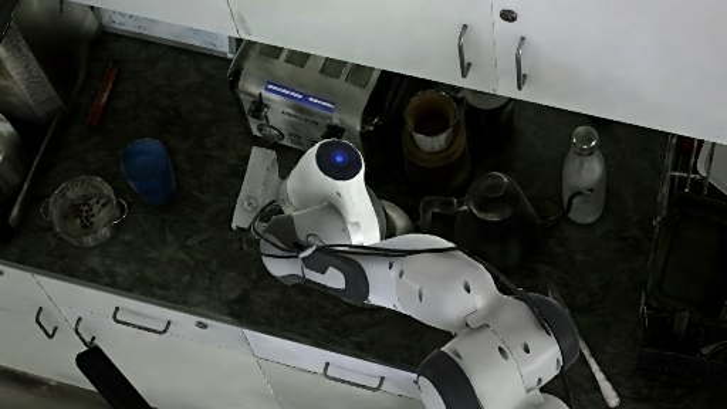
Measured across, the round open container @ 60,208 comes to 0.12 m.
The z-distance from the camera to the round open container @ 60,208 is 2.88 m.
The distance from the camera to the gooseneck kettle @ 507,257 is 2.70 m.
